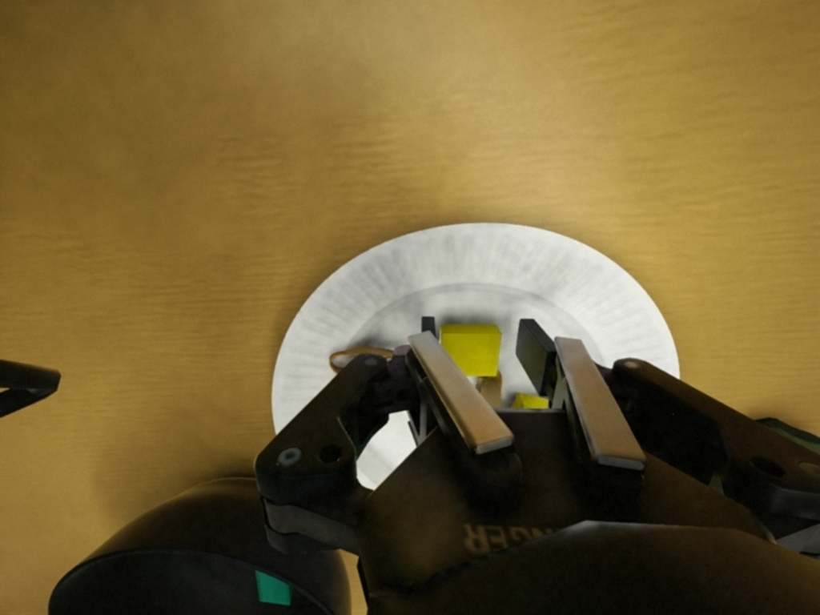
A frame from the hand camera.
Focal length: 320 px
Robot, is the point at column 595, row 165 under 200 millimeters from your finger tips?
yes

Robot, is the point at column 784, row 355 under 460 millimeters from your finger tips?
yes

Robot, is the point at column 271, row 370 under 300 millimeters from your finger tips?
yes

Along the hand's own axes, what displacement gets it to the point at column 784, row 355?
right by 183 millimeters, down by 19 millimeters, forward by 17 millimeters

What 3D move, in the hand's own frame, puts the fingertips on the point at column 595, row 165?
right by 53 millimeters, up by 83 millimeters, forward by 16 millimeters

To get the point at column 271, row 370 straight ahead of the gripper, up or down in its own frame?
down

